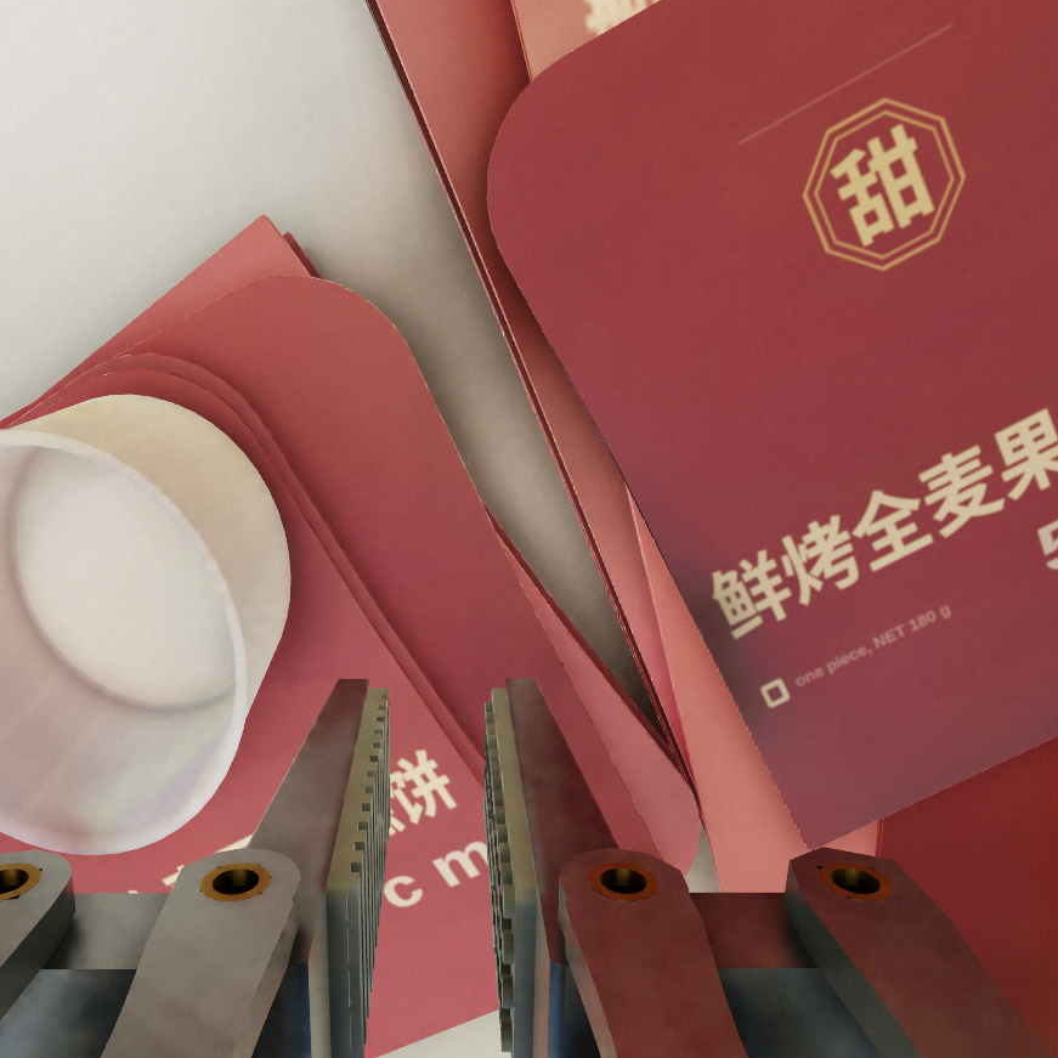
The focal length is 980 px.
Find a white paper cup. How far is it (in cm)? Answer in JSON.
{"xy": [86, 666], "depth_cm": 24.4}
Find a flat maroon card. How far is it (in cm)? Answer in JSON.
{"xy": [486, 627], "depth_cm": 23.7}
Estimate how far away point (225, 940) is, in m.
0.077
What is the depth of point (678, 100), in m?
0.205
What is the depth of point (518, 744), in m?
0.123
